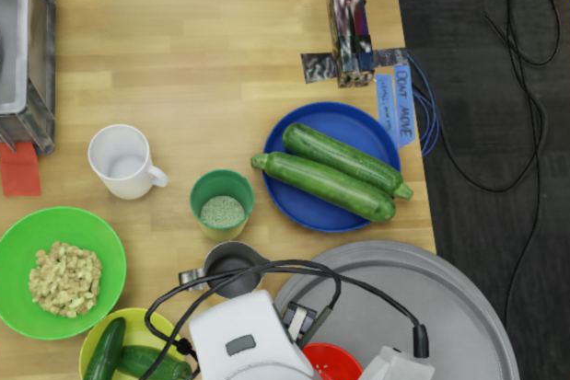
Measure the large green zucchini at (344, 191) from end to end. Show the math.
True size ≈ 18.9 cm
Opposite edges: (259, 153), (394, 213)
Apparent size = √((394 − 259)² + (213 − 153)²) = 148 px
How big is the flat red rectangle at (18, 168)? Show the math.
True size ≈ 7.0 cm
Opposite edges: (15, 142), (21, 195)
Apparent size = √((21 − 15)² + (195 − 142)²) = 53 px
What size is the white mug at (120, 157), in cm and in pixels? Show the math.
True size ≈ 10.1 cm
Opposite edges: (104, 127), (142, 195)
Apparent size = √((142 − 104)² + (195 − 127)²) = 78 px
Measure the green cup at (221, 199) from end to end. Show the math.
True size ≈ 8.8 cm
Opposite edges: (204, 233), (235, 172)
Apparent size = √((235 − 204)² + (233 − 172)²) = 68 px
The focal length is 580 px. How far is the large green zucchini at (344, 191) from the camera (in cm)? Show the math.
Depth = focal length × true size / apparent size = 580 × 18.9 / 148 = 74.1 cm
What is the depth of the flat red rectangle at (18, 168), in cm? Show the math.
Depth = focal length × true size / apparent size = 580 × 7.0 / 53 = 76.6 cm
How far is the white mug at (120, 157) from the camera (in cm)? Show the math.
Depth = focal length × true size / apparent size = 580 × 10.1 / 78 = 75.1 cm
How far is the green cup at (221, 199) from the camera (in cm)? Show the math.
Depth = focal length × true size / apparent size = 580 × 8.8 / 68 = 75.1 cm
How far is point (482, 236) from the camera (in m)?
1.573
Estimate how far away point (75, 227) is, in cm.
72.2
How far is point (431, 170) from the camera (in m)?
1.621
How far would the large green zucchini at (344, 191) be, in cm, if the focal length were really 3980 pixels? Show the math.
Depth = focal length × true size / apparent size = 3980 × 18.9 / 148 = 508.3 cm
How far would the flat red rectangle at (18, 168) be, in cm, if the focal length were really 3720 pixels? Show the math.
Depth = focal length × true size / apparent size = 3720 × 7.0 / 53 = 491.3 cm
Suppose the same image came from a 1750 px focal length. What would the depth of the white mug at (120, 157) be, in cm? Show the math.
Depth = focal length × true size / apparent size = 1750 × 10.1 / 78 = 226.6 cm
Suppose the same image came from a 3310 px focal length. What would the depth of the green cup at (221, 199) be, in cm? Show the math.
Depth = focal length × true size / apparent size = 3310 × 8.8 / 68 = 428.4 cm
